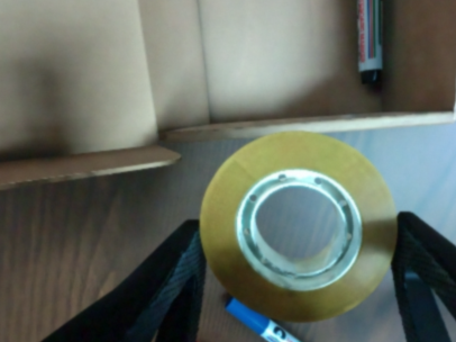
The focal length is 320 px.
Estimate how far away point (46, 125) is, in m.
0.121
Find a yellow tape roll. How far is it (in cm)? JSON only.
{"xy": [329, 291], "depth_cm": 9.3}
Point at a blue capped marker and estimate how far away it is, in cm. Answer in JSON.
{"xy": [273, 331], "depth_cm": 27.1}
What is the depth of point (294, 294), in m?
0.092
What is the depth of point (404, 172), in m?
0.252
